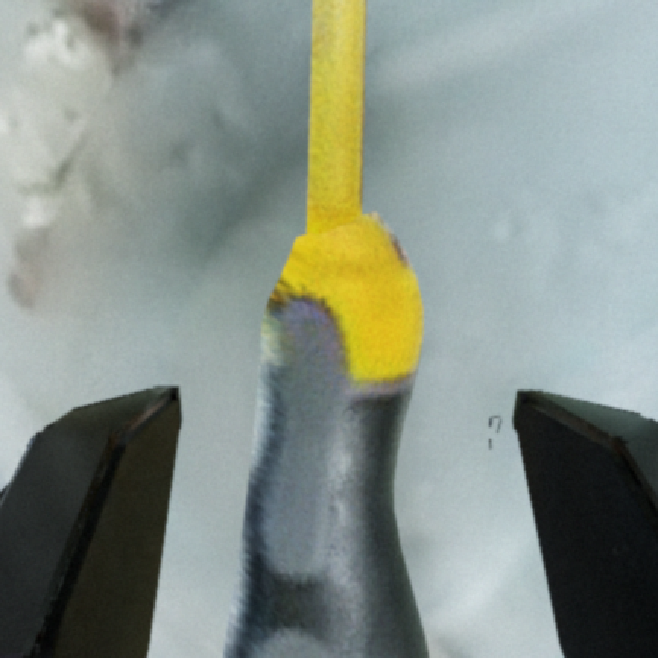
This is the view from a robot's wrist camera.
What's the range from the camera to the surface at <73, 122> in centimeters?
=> Depth: 12.5 cm.
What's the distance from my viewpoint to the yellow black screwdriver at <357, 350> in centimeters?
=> It's roughly 9.8 cm from the lens.
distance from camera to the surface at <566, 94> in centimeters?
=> Close to 10.4 cm.
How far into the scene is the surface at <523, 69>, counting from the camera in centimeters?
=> Maybe 10.5 cm.
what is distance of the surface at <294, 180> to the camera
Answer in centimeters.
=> Looks like 11.7 cm.
